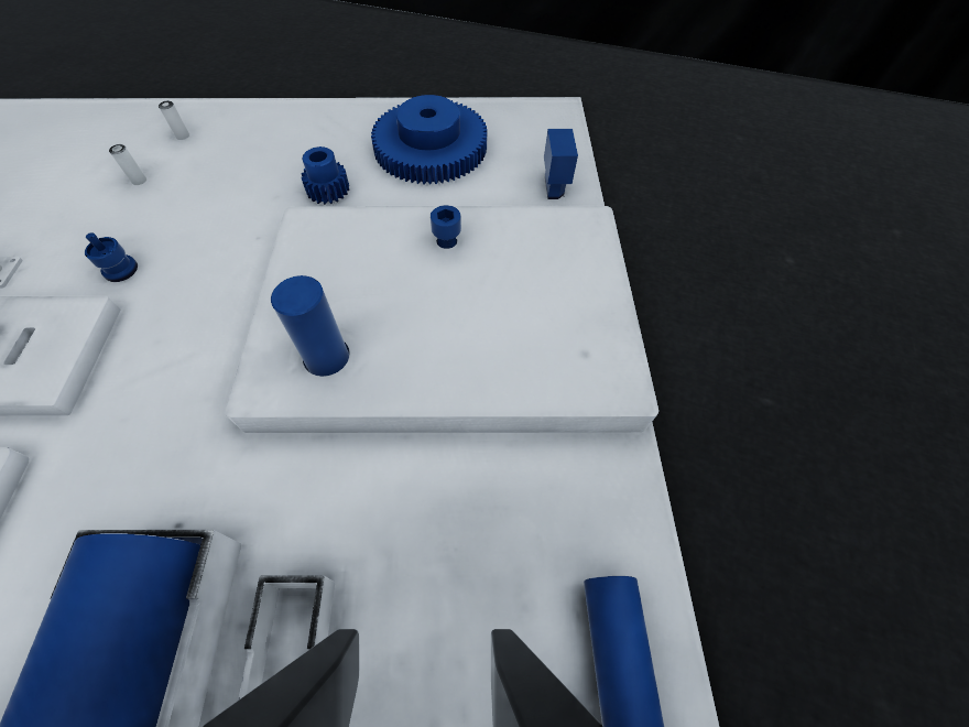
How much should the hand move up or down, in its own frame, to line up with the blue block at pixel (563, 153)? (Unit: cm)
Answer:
Up by 14.9 cm
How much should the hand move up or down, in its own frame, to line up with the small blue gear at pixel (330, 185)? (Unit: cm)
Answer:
Up by 13.9 cm
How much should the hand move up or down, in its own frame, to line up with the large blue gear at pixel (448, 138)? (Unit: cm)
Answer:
Up by 16.7 cm
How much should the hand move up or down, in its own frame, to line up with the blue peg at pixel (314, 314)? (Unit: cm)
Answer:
Up by 7.1 cm
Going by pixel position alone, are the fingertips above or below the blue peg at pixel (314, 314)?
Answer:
Below
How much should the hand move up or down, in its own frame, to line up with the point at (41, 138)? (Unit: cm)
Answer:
Up by 17.8 cm
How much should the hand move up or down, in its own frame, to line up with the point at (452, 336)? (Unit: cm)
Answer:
Up by 6.4 cm
